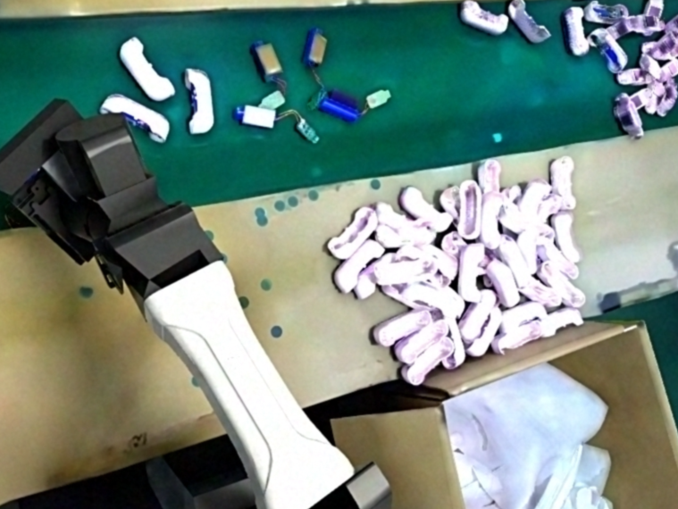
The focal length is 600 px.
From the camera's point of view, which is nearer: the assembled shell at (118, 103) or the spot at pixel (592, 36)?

the assembled shell at (118, 103)

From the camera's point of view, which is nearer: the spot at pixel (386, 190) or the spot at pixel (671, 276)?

the spot at pixel (386, 190)

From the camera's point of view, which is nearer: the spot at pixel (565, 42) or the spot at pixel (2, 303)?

the spot at pixel (2, 303)

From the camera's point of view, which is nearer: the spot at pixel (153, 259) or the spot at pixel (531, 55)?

the spot at pixel (153, 259)

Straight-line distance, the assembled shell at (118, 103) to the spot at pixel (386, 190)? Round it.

41 cm

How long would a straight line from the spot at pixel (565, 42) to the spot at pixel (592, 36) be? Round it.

6 cm

